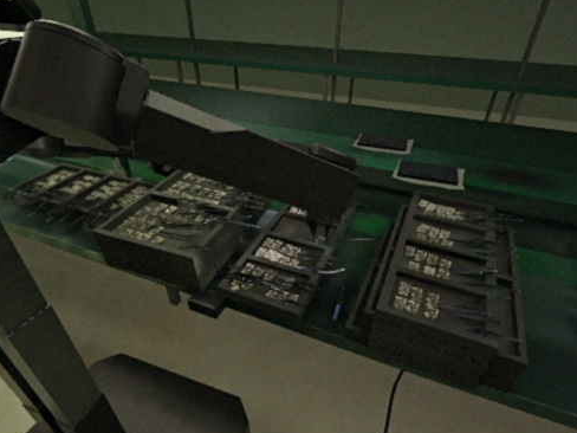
**Where along the depth axis is the black rectangular panel @ column 427, row 176, counting from the camera? [mm]**
1349 mm

**Which is further into the scene, the surface at column 25, row 91 or the dark grey divided tray @ column 101, row 175?**
the dark grey divided tray @ column 101, row 175

**Is the surface at column 202, row 148 at a shallower depth than the large dark grey tray @ column 175, row 266?**
yes

